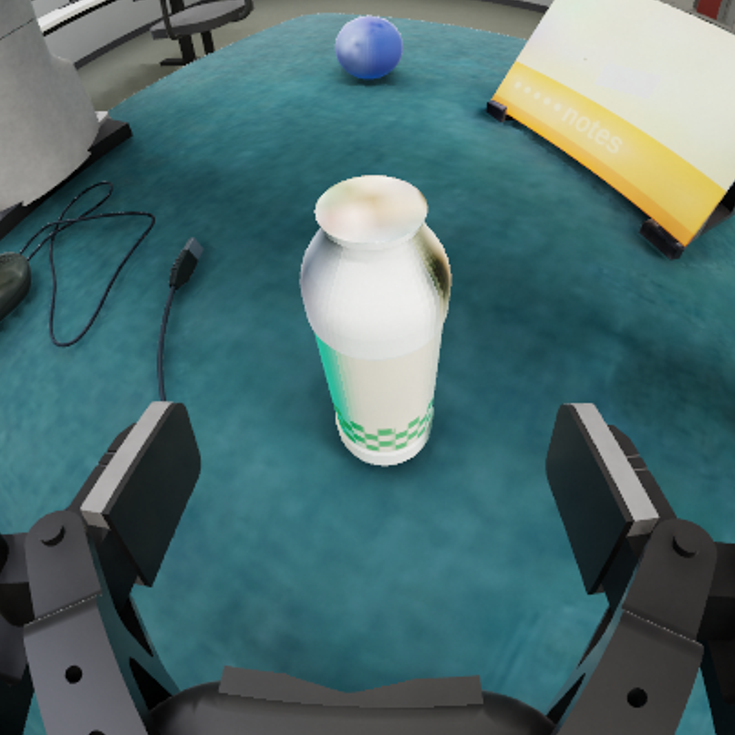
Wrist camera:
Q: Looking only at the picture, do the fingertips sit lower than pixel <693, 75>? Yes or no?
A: Yes.
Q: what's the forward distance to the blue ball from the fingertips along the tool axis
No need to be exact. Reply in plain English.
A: Looking down the gripper's axis, the fingertips are behind the blue ball by 35 cm.
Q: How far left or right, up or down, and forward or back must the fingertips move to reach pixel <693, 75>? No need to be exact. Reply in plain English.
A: From the current fingertip position, pixel <693, 75> is reached by moving 21 cm right, 13 cm up and 19 cm forward.
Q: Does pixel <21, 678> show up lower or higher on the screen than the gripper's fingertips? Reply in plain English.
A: In the 2D image, pixel <21, 678> appears lower than the gripper's fingertips.
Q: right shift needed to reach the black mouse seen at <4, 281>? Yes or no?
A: No.
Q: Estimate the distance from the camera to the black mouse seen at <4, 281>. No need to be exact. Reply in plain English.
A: The range from the camera to the black mouse seen at <4, 281> is 21 cm.
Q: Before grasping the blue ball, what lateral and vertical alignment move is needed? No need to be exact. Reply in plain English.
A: The horizontal and vertical correction to target the blue ball is 2 cm left and 14 cm up.
